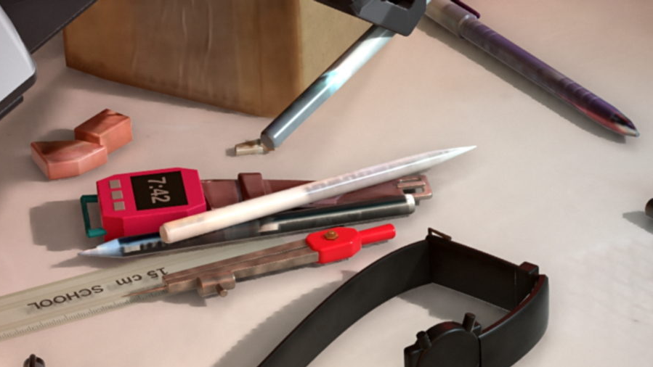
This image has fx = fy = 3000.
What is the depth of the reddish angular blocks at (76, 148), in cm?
132.4
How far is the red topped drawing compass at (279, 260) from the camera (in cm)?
124.4
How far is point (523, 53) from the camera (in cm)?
131.7
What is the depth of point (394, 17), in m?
1.153
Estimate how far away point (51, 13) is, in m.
0.950
